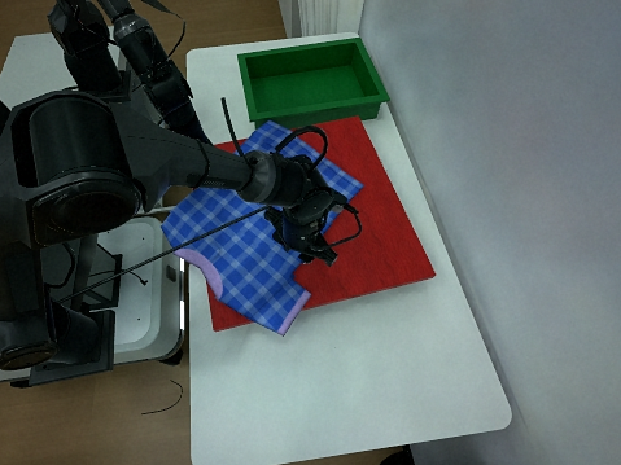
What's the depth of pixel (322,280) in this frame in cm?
65.4 centimetres
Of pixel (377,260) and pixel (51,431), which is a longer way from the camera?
pixel (51,431)
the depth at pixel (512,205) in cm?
60.1 centimetres
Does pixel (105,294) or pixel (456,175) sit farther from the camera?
pixel (105,294)
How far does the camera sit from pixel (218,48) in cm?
108.3 centimetres
